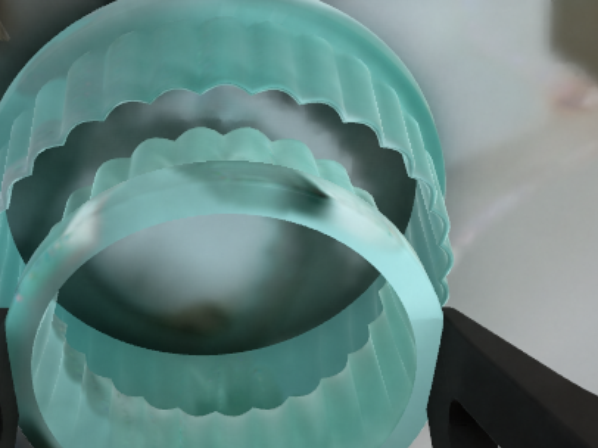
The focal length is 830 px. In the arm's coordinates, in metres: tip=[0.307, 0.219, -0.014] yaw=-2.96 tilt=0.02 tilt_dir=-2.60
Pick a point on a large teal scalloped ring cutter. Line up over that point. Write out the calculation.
Large teal scalloped ring cutter: pixel (122, 70)
Going straight down, the gripper lands at: (214, 193)
Offset right in the image ~ -0.016 m
Offset up in the image ~ 0.035 m
Image right, in the arm's axes = (cos(yaw), sin(yaw)) = (cos(-2.96), sin(-2.96)) = (-0.984, -0.181)
Image up, in the arm's axes = (-sin(yaw), cos(yaw)) = (0.181, -0.984)
Move = offset right * image right + offset up * image up = -0.016 * (-0.984, -0.181) + 0.035 * (0.181, -0.984) = (0.022, -0.032) m
Target = tip + move = (0.307, 0.219) + (0.022, -0.032) = (0.329, 0.187) m
Distance to move = sqrt(0.022**2 + (-0.032)**2) = 0.039 m
Lined up already (within 0.02 m)? 0.039 >= 0.02, so no
